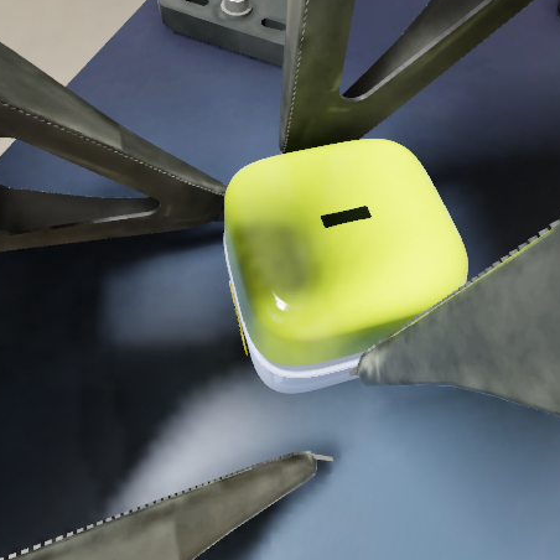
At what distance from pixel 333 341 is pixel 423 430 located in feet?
0.189

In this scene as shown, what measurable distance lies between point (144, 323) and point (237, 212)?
0.062m

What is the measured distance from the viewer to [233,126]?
0.159 meters

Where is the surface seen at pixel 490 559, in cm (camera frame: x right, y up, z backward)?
(5.0, -6.6, -11.0)

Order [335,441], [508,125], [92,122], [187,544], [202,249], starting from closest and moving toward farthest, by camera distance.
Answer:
[187,544]
[92,122]
[335,441]
[202,249]
[508,125]

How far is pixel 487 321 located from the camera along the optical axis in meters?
0.040

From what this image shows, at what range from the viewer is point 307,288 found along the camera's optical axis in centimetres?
7.6

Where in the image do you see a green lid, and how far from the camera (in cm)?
(320, 210), 8.2 cm

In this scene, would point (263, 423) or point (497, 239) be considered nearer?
point (263, 423)

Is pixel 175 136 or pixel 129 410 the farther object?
pixel 175 136

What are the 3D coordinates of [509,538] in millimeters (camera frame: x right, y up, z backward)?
(56, -63, -112)

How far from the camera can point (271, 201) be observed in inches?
3.24

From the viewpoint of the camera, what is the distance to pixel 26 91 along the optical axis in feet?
0.264

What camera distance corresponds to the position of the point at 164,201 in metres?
0.112

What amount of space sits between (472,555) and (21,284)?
14.2 centimetres

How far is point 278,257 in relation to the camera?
0.078 m

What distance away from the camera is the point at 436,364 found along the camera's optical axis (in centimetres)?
5.1

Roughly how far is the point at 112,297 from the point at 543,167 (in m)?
0.157
